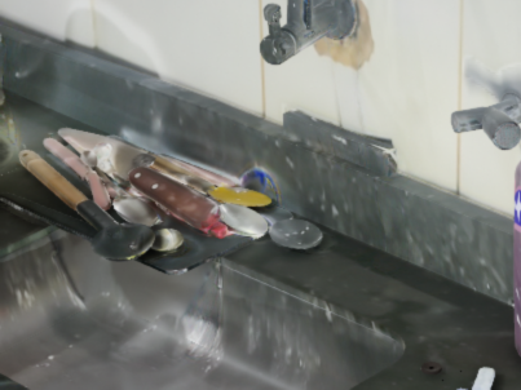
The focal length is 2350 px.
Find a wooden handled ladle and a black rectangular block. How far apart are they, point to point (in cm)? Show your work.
Wooden handled ladle: pixel (114, 243), depth ≈ 220.5 cm
Black rectangular block: pixel (343, 137), depth ≈ 219.5 cm
Offset across the image ≈ 23.6 cm
Depth offset = 220.5 - 219.5 = 1.0 cm
Total distance = √(offset across the image² + depth offset²) = √(23.6² + 1.0²) = 23.6 cm
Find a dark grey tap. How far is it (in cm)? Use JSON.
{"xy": [325, 5], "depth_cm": 214.3}
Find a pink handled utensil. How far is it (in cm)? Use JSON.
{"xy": [105, 204], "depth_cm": 227.3}
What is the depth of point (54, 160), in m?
2.38
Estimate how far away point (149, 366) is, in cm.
223.6
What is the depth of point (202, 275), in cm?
222.8
